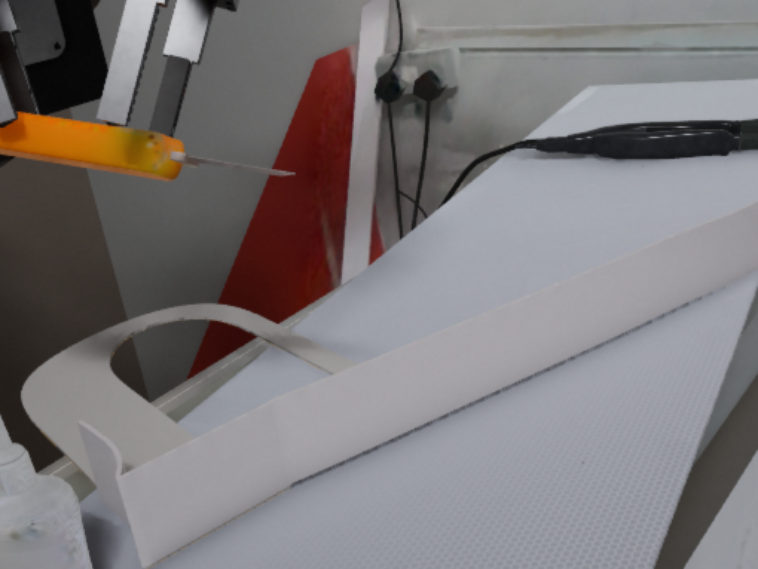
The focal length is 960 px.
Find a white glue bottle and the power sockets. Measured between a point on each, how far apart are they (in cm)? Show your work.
White glue bottle: at (27, 502), depth: about 41.9 cm
Power sockets: at (428, 75), depth: about 151.6 cm
Offset in the image plane: about 38.3 cm
Depth offset = 151.6 - 41.9 = 109.7 cm
Straight-line distance = sqrt(offset in the image plane^2 + depth offset^2) = sqrt(38.3^2 + 109.7^2) = 116.2 cm
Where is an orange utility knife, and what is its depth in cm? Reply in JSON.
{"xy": [128, 143], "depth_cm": 44.3}
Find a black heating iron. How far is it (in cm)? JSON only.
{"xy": [703, 138], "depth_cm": 92.7}
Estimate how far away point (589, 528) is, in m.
0.44
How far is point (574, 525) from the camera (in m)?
0.45
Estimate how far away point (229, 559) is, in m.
0.46
